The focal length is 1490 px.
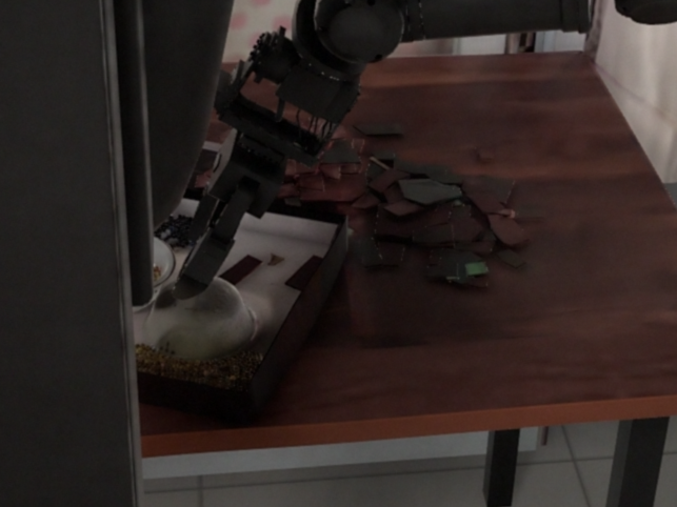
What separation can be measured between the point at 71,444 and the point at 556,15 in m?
0.53

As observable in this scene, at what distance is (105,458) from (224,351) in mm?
433

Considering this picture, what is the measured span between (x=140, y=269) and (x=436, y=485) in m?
1.42

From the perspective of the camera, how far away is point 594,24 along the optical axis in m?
1.96

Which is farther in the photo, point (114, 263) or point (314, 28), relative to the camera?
point (314, 28)

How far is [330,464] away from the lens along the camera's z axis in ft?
7.91

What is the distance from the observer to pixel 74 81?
0.86 meters

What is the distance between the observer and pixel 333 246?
1.55m

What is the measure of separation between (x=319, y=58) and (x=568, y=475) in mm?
1295

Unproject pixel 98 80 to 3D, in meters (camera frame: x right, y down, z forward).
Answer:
(-0.137, -0.100, 0.865)

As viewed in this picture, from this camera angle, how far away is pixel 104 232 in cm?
92.7

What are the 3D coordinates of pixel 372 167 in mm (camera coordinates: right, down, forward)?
(39, -100, 1742)

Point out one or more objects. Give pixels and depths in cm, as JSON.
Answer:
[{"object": "shallow rectangular tray", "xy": [278, 235], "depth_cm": 162.8}]

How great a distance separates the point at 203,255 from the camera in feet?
4.45

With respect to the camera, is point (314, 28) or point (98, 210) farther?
point (314, 28)

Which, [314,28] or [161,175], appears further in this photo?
[314,28]

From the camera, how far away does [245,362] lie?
145.1 centimetres

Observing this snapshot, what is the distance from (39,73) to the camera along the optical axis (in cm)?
85.8
